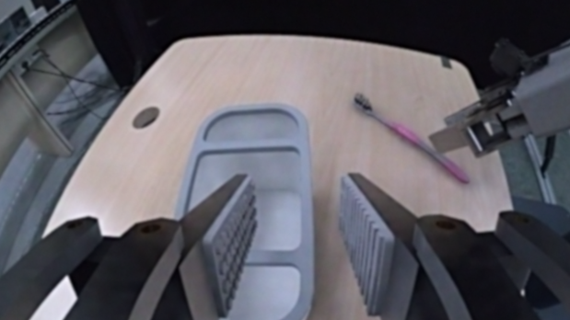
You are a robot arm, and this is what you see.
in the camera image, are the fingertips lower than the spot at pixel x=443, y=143 Yes.
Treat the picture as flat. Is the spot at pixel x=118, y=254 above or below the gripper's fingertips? The spot at pixel x=118, y=254 appears below the gripper's fingertips in the picture.
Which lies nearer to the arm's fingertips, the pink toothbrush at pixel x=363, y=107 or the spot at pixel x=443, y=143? It's the spot at pixel x=443, y=143.
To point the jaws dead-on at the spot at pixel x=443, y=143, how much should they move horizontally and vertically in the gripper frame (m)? Shift 0.149 m right and 0.010 m up.
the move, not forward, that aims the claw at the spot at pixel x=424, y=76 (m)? Just 0.209 m right and 0.105 m up.
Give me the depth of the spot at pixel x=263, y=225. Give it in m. About 0.262 m.
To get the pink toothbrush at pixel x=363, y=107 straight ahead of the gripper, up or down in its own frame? It's up.
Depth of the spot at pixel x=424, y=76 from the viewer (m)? That's 0.389 m.
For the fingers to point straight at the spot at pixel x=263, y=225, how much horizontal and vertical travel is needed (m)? Adjust 0.033 m left and 0.072 m down.
